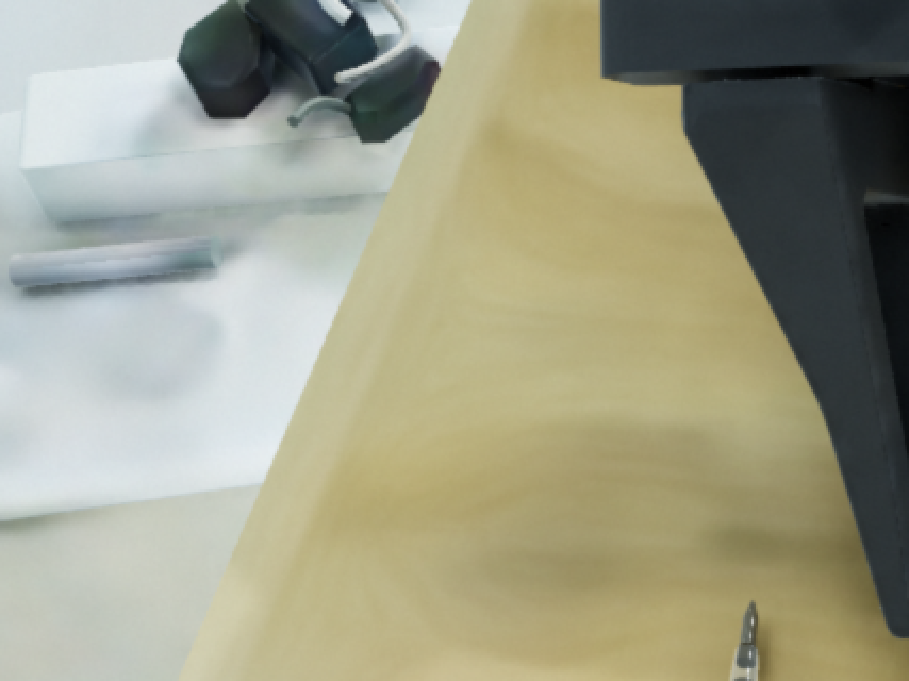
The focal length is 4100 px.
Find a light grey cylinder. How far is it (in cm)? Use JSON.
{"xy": [171, 262], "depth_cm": 148.5}
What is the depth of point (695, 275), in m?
0.61
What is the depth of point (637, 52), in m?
0.53
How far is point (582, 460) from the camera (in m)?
0.60
